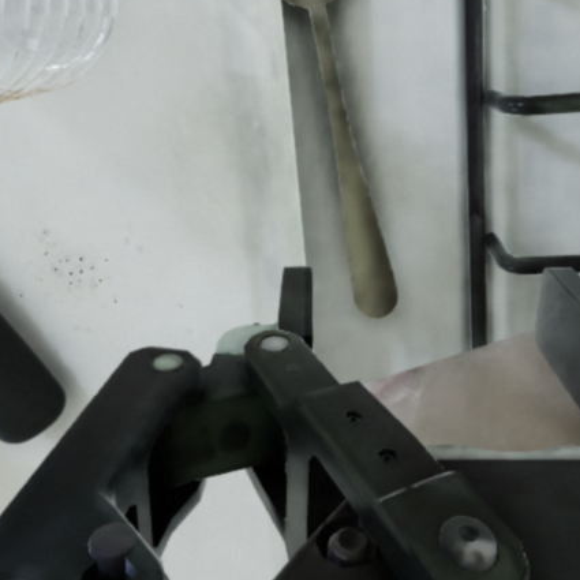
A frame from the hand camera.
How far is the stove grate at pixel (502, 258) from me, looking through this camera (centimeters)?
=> 24.0
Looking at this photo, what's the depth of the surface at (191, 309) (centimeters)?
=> 24.3
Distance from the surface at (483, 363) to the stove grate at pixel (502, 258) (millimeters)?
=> 57
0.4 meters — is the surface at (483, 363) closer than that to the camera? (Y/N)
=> Y
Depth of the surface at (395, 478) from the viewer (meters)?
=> 0.086
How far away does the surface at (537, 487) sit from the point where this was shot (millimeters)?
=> 93
